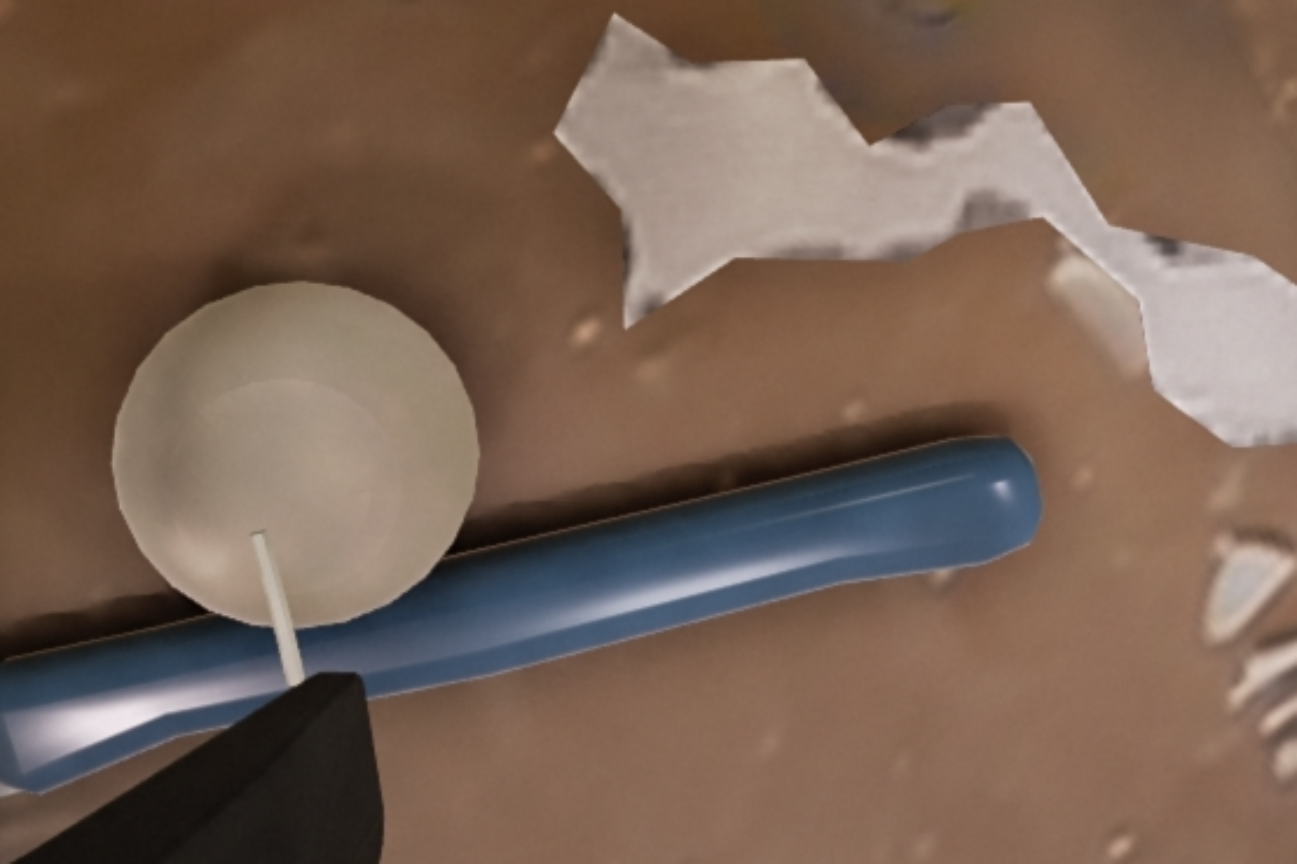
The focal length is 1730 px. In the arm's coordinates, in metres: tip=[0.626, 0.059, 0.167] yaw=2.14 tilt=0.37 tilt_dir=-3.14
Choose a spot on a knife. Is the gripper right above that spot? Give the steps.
Knife: pixel (954, 520)
Where the gripper would land: (707, 452)
Offset right in the picture ~ 0.027 m
Offset up in the picture ~ -0.006 m
Picture right, in the arm's axes = (cos(yaw), sin(yaw)) = (cos(2.14), sin(2.14)) = (-0.539, 0.842)
Picture up, in the arm's axes = (-sin(yaw), cos(yaw)) = (-0.842, -0.539)
Move = offset right * picture right + offset up * picture up = 0.027 * (-0.539, 0.842) + (-0.006) * (-0.842, -0.539) = (-0.010, 0.026) m
New position = tip + move = (0.626, 0.059) + (-0.010, 0.026) = (0.616, 0.085) m
Distance to move = sqrt((-0.010)**2 + 0.026**2) = 0.028 m
Lined up (within 0.02 m)? 0.028 >= 0.02, so no
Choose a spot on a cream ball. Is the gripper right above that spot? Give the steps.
Cream ball: pixel (347, 415)
Where the gripper would land: (707, 452)
Offset right in the picture ~ -0.037 m
Offset up in the picture ~ 0.013 m
Picture right, in the arm's axes = (cos(yaw), sin(yaw)) = (cos(2.14), sin(2.14)) = (-0.539, 0.842)
Picture up, in the arm's axes = (-sin(yaw), cos(yaw)) = (-0.842, -0.539)
Move = offset right * picture right + offset up * picture up = -0.037 * (-0.539, 0.842) + 0.013 * (-0.842, -0.539) = (0.009, -0.038) m
New position = tip + move = (0.626, 0.059) + (0.009, -0.038) = (0.635, 0.021) m
Distance to move = sqrt(0.009**2 + (-0.038)**2) = 0.039 m
Lined up (within 0.02 m)? 0.039 >= 0.02, so no
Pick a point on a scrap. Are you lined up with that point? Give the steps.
Scrap: pixel (687, 209)
Where the gripper would land: (707, 452)
Offset right in the picture ~ -0.002 m
Offset up in the picture ~ 0.029 m
Picture right, in the arm's axes = (cos(yaw), sin(yaw)) = (cos(2.14), sin(2.14)) = (-0.539, 0.842)
Picture up, in the arm's axes = (-sin(yaw), cos(yaw)) = (-0.842, -0.539)
Move = offset right * picture right + offset up * picture up = -0.002 * (-0.539, 0.842) + 0.029 * (-0.842, -0.539) = (-0.023, -0.017) m
New position = tip + move = (0.626, 0.059) + (-0.023, -0.017) = (0.603, 0.042) m
Distance to move = sqrt((-0.023)**2 + (-0.017)**2) = 0.029 m
Lined up (within 0.02 m)? 0.029 >= 0.02, so no
